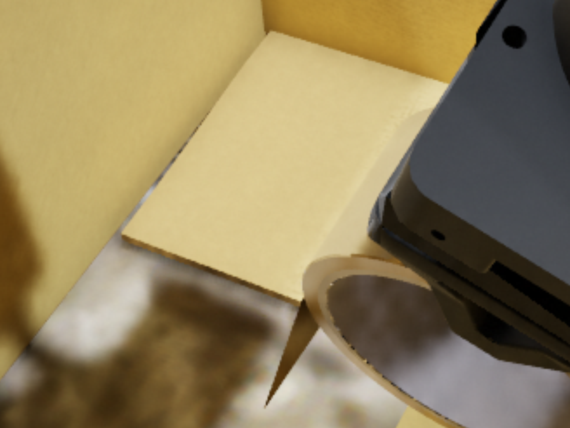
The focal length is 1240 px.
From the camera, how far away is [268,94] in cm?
54.4

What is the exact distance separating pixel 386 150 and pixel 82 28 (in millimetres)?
166

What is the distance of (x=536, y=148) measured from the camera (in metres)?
0.18

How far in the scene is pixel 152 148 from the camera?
0.51 metres

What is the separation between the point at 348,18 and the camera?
54.2 centimetres

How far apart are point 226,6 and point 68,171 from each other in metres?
0.12

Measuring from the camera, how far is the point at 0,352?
1.509 ft

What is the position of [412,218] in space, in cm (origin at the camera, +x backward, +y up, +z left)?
(-18.7, -0.1, -1.9)

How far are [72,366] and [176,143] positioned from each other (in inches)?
4.42

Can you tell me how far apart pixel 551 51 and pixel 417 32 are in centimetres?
34.2

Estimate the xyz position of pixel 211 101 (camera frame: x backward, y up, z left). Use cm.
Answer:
(-54.8, 4.9, 3.2)

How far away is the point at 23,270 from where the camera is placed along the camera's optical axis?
455 millimetres

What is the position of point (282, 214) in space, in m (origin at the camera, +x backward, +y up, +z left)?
(-0.500, 0.000, 0.001)

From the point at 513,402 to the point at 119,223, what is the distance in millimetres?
221

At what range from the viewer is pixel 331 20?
1.796 ft

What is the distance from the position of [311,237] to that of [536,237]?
0.31 meters

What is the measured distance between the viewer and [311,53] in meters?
0.56

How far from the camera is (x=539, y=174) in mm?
182
